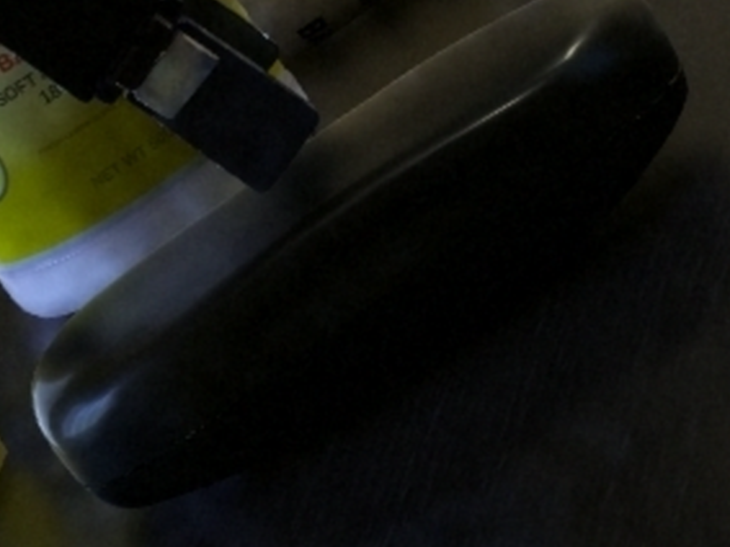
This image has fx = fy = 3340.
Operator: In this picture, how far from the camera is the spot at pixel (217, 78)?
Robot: 713mm
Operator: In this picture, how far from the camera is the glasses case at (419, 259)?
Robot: 730mm
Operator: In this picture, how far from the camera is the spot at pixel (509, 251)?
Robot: 733mm
